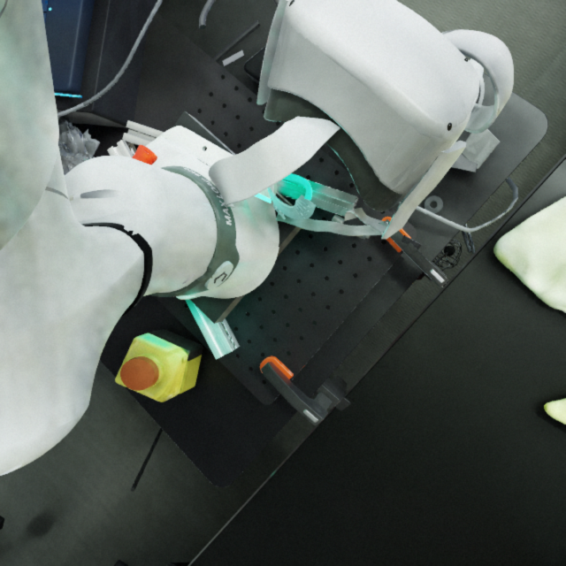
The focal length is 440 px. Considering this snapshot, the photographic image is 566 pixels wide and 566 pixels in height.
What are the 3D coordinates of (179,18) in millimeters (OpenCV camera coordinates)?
(-142, -361, 599)

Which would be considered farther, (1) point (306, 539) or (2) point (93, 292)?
(1) point (306, 539)

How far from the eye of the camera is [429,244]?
0.528 metres

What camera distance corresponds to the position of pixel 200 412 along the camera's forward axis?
62.4 cm

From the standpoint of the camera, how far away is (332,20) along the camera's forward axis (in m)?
0.312

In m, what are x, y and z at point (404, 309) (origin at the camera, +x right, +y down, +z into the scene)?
(0.349, 0.075, 1.262)

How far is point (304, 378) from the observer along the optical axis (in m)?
0.579

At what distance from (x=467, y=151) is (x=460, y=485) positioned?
42.6cm

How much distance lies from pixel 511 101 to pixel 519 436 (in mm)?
406

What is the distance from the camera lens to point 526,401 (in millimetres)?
553

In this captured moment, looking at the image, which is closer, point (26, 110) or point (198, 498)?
point (26, 110)

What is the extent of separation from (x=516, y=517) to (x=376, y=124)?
53.4 centimetres

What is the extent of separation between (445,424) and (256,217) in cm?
37.1

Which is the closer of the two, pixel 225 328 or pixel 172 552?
pixel 225 328

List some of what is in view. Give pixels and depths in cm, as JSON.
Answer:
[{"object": "vr headset", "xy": [408, 126], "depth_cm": 30.6}, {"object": "emergency stop button", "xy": [141, 370], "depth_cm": 52.4}]

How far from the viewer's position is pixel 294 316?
0.565 meters

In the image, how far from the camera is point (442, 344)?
1.893ft

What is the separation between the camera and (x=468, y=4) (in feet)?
3.872
